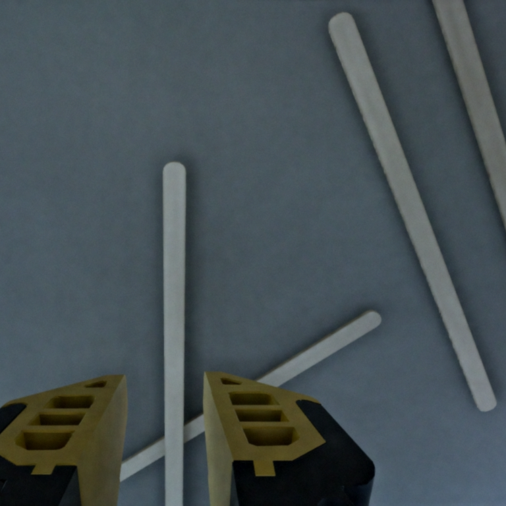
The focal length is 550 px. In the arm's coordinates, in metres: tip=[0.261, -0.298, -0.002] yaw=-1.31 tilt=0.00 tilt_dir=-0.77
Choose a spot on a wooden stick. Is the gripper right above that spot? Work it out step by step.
Wooden stick: at (174, 326)
Where the gripper would land: (167, 362)
Error right in the image ≈ 0.003 m
Error up in the image ≈ 0.014 m
Image right, in the arm's axes = (cos(yaw), sin(yaw)) = (cos(-1.31), sin(-1.31)) = (0.258, -0.966)
Image up, in the arm's axes = (-sin(yaw), cos(yaw)) = (0.966, 0.258)
Move = error right × image right + error up × image up = 0.003 × (0.258, -0.966) + 0.014 × (0.966, 0.258) = (0.014, 0.001) m
Goal = tip + move = (0.261, -0.298) + (0.014, 0.001) = (0.275, -0.297) m
Length of the move = √(0.014² + 0.001²) = 0.014 m
Lined up (within 0.02 m)? 0.014 < 0.02, so yes
